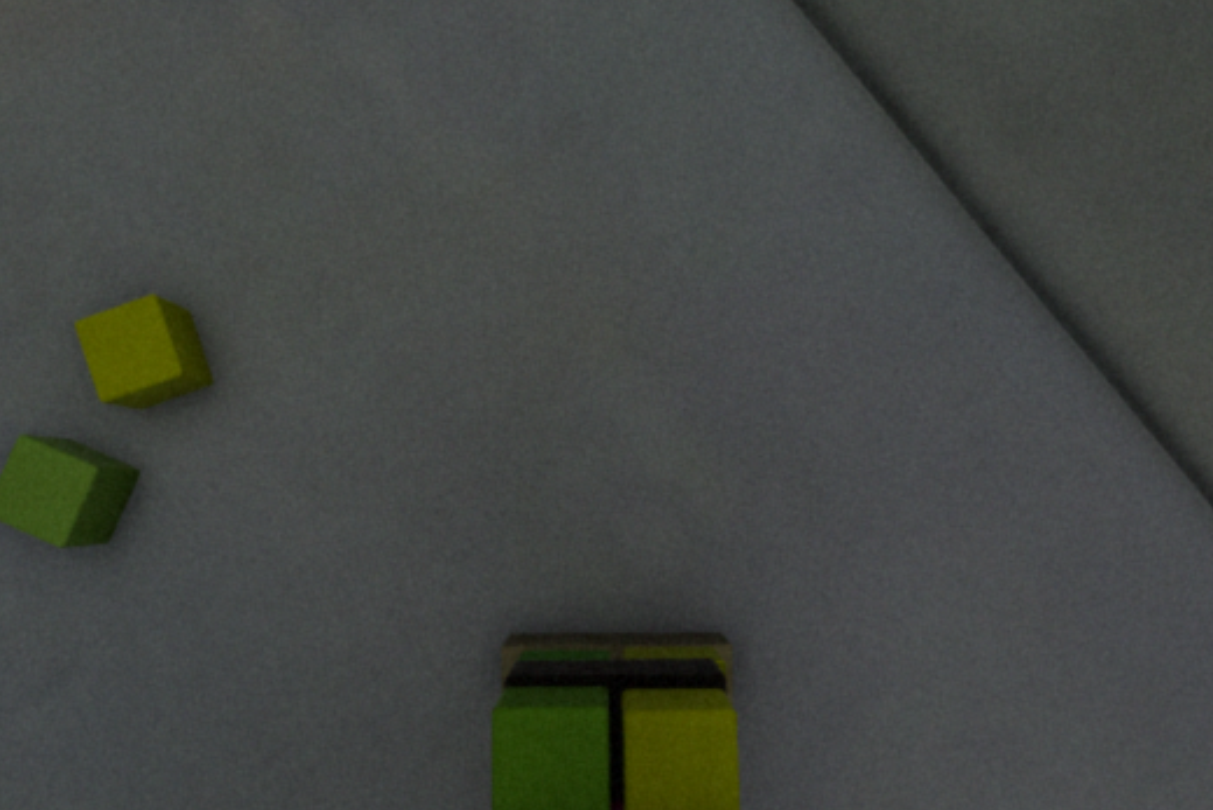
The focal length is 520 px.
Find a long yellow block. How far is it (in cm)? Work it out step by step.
Location: (665, 780)
Edges: (623, 765), (739, 765)
Size in pixels = 739 − 623 = 116 px
Physical size ≈ 2.6 cm
Depth = focal length × physical size / size in pixels = 520 × 2.6 / 116 = 11.7 cm
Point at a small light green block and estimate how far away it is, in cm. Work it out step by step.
Location: (73, 484)
Edges: (41, 539), (83, 444)
Size in pixels = √((83 − 41)² + (539 − 444)²) = 104 px
Physical size ≈ 3.3 cm
Depth = focal length × physical size / size in pixels = 520 × 3.3 / 104 = 16.5 cm
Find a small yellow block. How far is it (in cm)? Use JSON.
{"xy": [150, 327], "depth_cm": 16.7}
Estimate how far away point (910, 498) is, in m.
0.179
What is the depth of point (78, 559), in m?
0.181
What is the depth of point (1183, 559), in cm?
17.8
